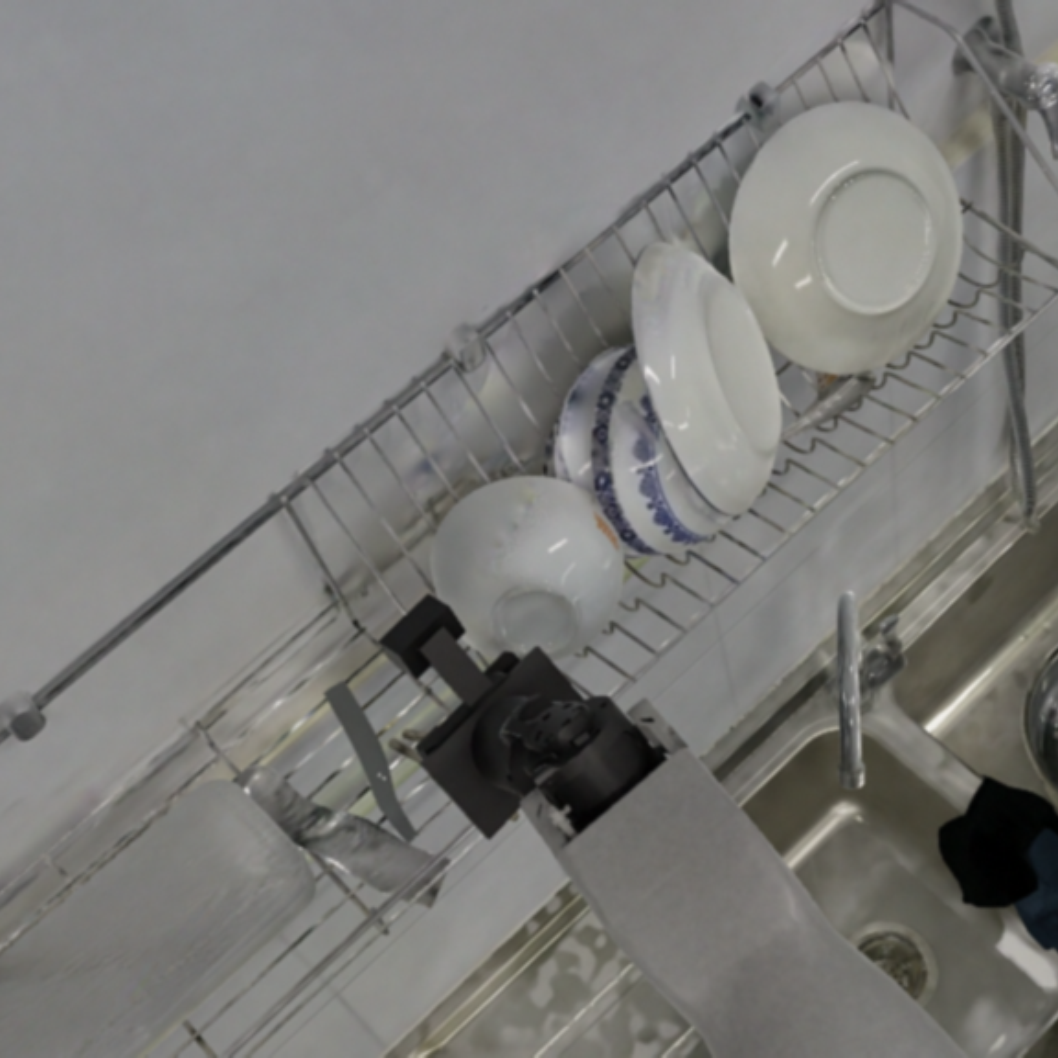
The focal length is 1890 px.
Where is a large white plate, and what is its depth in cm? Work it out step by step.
Pixel: (886, 208)
Edges: (845, 101), (845, 374)
Apparent size = 374 - 101 = 273 px
Actual size ≈ 20.4 cm
Distance = focal length * actual size / apparent size = 1890 * 20.4 / 273 = 141.2 cm
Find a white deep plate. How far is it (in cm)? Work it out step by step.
Pixel: (731, 445)
Edges: (664, 242), (751, 503)
Apparent size = sqrt((751 - 664)^2 + (503 - 242)^2) = 275 px
Actual size ≈ 19.3 cm
Distance = focal length * actual size / apparent size = 1890 * 19.3 / 275 = 132.6 cm
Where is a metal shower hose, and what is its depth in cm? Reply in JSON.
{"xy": [1012, 362], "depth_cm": 183.8}
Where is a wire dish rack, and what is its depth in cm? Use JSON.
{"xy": [28, 722], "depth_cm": 120.5}
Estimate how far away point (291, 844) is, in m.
1.270
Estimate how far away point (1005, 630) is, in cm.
224.6
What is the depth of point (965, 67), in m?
1.561
